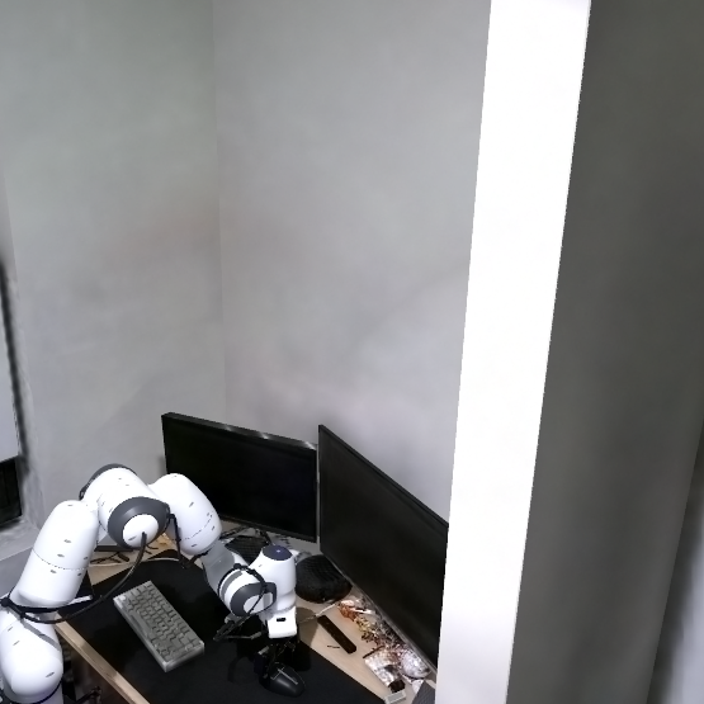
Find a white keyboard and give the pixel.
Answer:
[182,641]

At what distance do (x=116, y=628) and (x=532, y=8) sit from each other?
5.923 feet

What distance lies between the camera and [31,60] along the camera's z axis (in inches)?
79.06

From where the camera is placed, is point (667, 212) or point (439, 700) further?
point (439, 700)

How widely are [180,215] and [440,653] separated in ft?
5.304

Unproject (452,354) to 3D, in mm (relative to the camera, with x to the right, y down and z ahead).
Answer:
(255, 8, 2053)

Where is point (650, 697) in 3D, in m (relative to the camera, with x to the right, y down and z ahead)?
(0.700, 0.814, 1.890)

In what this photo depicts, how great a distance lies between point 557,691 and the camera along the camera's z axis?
143.2 cm

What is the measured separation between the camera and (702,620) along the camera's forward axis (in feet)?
5.753

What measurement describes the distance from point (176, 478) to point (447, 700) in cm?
65.6

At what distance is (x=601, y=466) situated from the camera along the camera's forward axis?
4.286ft

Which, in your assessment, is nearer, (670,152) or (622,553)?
(670,152)

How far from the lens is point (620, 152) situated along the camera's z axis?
1068 mm

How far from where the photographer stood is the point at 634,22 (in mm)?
1004

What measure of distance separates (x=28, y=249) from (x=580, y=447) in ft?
5.195

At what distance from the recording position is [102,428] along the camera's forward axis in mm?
2449

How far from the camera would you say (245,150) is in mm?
2415

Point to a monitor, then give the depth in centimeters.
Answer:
[273,464], 223.5 centimeters

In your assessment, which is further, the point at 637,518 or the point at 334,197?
the point at 334,197
